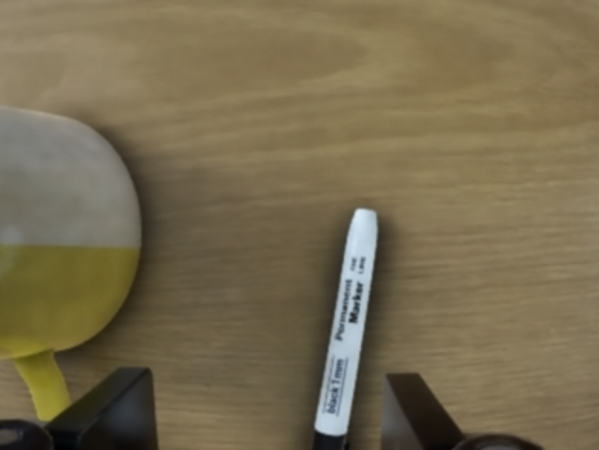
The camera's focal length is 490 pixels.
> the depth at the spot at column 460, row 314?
About 18.5 cm.
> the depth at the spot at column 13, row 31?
About 19.3 cm.
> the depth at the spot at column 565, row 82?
About 18.7 cm.
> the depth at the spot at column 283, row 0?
About 19.0 cm.
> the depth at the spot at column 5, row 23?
About 19.3 cm.
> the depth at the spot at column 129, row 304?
About 18.8 cm.
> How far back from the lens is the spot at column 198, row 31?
About 19.0 cm.
